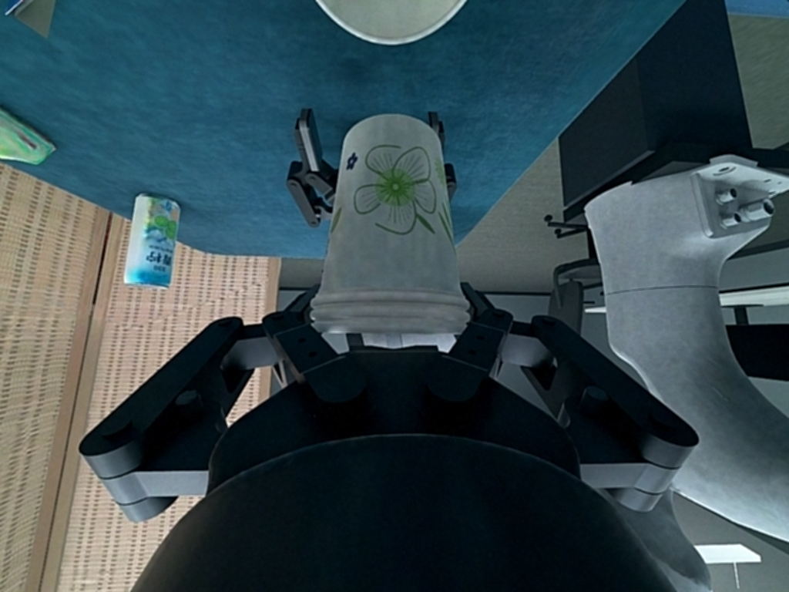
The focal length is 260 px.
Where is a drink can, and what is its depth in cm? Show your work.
Pixel: (156, 264)
Edges: (145, 288), (159, 195)
Span in the image = sqrt((159 - 145)**2 + (288 - 195)**2) = 94 px
True span ~ 15.4 cm
Depth = focal length * true span / span in the image = 260 * 15.4 / 94 = 42.6 cm
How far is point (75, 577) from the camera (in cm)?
66.7
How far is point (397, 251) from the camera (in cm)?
9.6
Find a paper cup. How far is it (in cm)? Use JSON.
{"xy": [381, 164], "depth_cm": 10.6}
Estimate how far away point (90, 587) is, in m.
0.666
